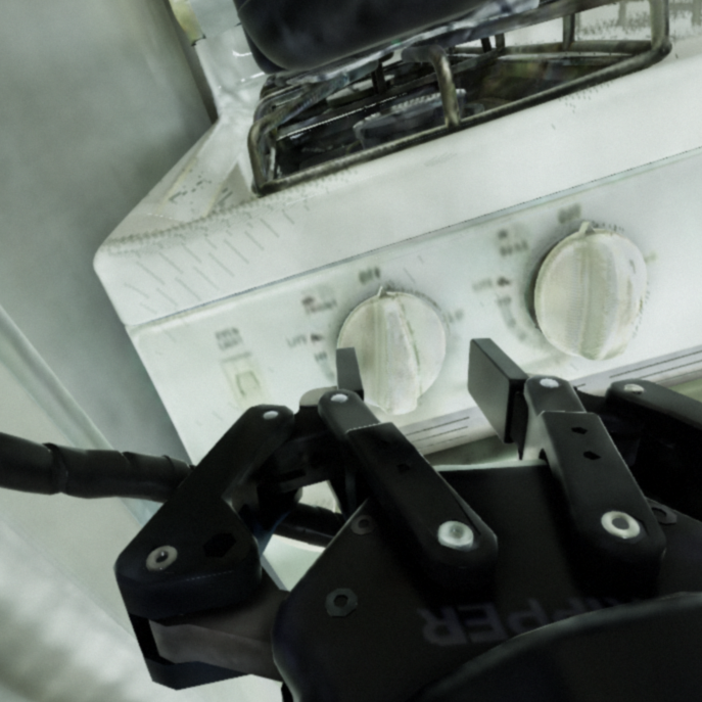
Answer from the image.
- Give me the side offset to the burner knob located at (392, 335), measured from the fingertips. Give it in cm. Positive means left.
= +0.4
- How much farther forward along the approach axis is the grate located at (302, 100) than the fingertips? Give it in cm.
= 12.8
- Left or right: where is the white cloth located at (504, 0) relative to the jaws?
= right
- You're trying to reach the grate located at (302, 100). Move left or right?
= left
